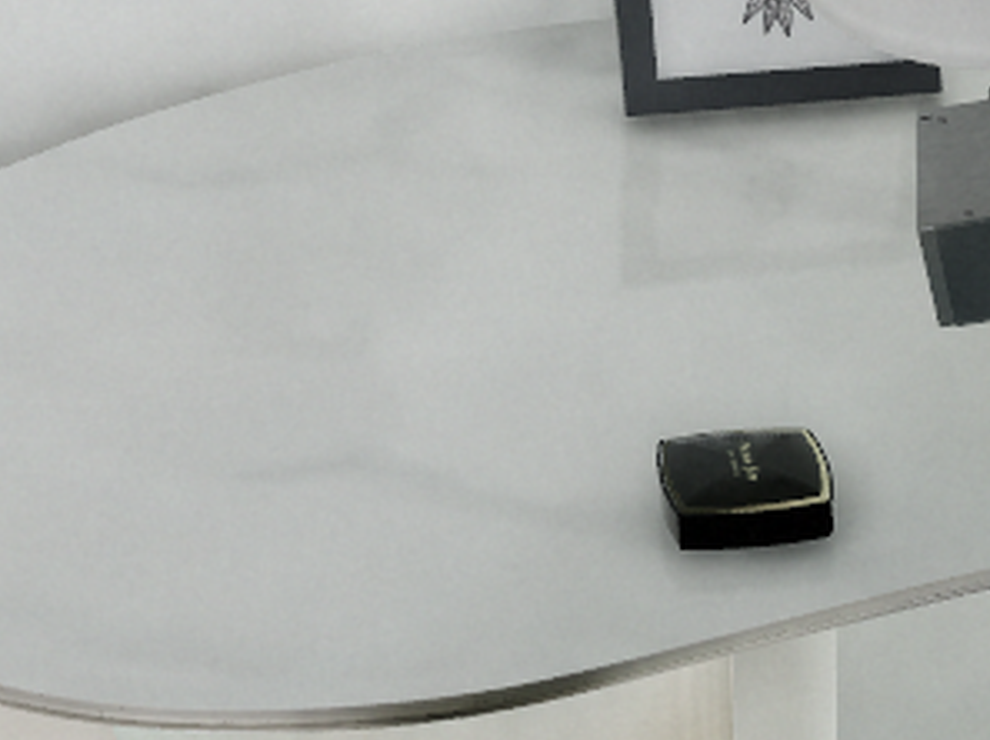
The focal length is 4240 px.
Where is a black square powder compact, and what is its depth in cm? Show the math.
Pixel: (781, 478)
Opposite edges: (657, 494), (832, 483)
Size in pixels = sqrt((832 - 657)**2 + (494 - 483)**2) = 175 px
Actual size ~ 7.1 cm
Distance from the camera = focal length * actual size / size in pixels = 4240 * 7.1 / 175 = 172.0 cm
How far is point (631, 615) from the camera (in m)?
1.660
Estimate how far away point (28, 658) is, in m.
1.625
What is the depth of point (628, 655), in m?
1.635
